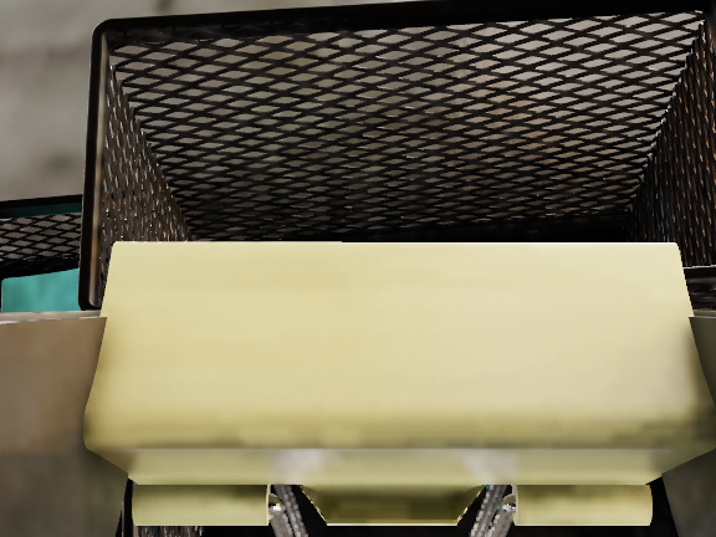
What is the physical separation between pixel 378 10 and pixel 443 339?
0.101 m

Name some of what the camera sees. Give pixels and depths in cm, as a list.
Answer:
- black mesh desk organizer (676,184): 21.3 cm
- yellow binder clip (486,335): 9.0 cm

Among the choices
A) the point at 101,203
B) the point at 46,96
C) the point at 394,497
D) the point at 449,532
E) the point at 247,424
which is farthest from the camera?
the point at 46,96

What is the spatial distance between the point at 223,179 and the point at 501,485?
0.592 ft

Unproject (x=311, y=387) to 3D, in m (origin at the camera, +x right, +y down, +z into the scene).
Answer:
(-0.004, 0.009, 0.086)

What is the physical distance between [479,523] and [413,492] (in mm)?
11

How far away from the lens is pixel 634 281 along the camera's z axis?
94 mm

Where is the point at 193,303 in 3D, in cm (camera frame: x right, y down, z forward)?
(-1.4, 0.3, 9.2)

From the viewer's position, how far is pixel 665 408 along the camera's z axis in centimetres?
8.5

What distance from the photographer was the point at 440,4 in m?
0.179

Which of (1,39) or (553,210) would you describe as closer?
(553,210)

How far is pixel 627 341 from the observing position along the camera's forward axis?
0.294 ft

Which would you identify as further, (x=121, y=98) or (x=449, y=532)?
(x=449, y=532)

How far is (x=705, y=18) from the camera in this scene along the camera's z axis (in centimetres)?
18.6

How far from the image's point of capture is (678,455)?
89 millimetres

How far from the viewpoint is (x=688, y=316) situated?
92mm

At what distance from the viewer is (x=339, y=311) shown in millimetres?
92
